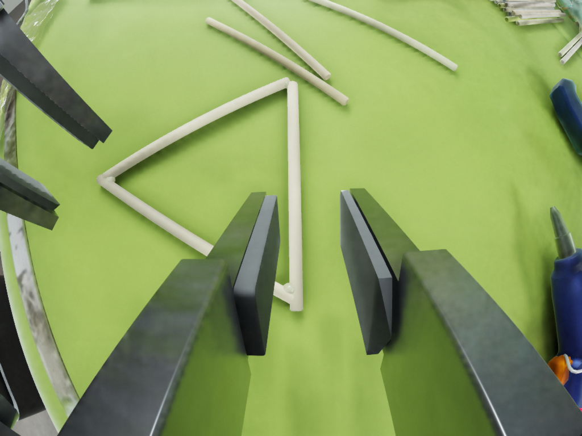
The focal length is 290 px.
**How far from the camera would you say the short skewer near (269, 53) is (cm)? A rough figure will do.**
Around 13 centimeters.

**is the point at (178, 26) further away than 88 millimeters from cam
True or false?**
True.

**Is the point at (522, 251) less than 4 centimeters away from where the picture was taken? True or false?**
False.

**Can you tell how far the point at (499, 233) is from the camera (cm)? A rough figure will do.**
Around 11 centimeters.

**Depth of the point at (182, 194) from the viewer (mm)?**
Around 115 millimeters.

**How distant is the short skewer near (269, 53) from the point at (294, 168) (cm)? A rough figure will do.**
Around 6 centimeters.

